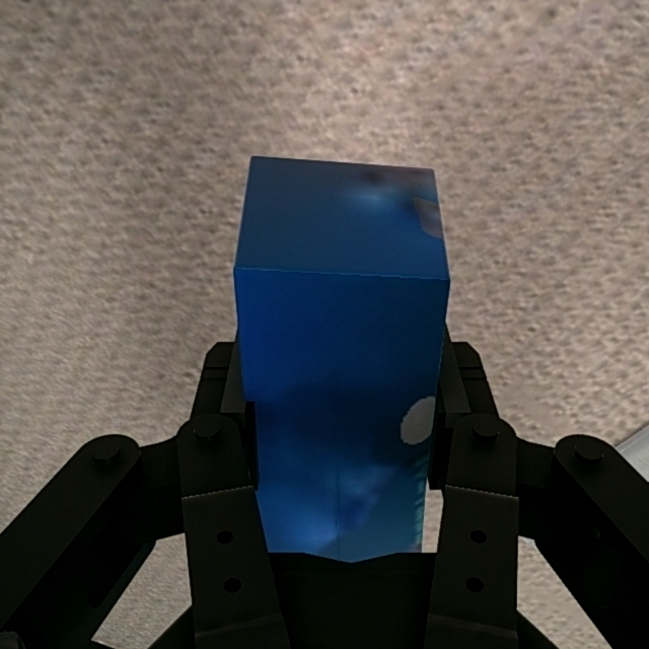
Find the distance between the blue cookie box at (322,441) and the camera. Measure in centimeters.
15.3
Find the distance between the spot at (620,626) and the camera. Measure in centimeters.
12.3
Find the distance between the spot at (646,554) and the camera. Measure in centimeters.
11.5
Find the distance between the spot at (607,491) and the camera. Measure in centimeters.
12.6
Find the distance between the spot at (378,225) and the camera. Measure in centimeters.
14.8
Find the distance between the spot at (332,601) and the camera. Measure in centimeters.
10.8
